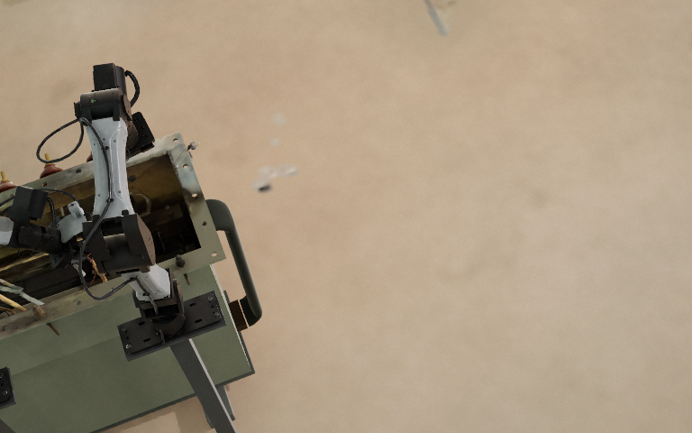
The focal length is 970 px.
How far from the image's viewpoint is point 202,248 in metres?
2.123

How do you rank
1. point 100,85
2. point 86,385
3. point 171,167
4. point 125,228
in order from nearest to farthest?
point 125,228, point 100,85, point 171,167, point 86,385

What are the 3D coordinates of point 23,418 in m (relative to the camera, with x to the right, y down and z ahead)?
(-0.816, 0.510, 2.466)

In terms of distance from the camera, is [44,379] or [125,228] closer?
[125,228]

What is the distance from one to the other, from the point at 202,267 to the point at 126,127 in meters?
0.507

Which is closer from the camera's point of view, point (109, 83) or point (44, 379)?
point (109, 83)

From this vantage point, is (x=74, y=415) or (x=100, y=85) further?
(x=74, y=415)

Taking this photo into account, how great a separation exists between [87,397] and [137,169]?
2.149 feet

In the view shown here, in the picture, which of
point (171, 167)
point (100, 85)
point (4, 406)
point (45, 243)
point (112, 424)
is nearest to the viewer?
point (100, 85)

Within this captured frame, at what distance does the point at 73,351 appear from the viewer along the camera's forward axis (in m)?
2.285

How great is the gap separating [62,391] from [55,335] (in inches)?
11.26

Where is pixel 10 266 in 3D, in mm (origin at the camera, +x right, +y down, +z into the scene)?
(-777, 116, 2253)

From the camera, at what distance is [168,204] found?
2402mm

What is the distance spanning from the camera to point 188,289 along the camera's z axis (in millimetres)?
2247

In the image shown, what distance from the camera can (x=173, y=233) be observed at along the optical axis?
2.377 m

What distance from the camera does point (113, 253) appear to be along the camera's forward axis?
63.99 inches

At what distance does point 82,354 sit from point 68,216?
0.396m

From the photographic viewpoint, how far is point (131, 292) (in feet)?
6.848

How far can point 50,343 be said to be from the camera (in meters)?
2.218

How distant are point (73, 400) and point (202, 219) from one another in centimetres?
68.1

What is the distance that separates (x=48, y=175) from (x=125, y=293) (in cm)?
43.8

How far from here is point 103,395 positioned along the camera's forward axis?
252.6 cm

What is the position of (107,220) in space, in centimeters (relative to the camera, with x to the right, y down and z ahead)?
(-38.9, 0.7, 158.9)
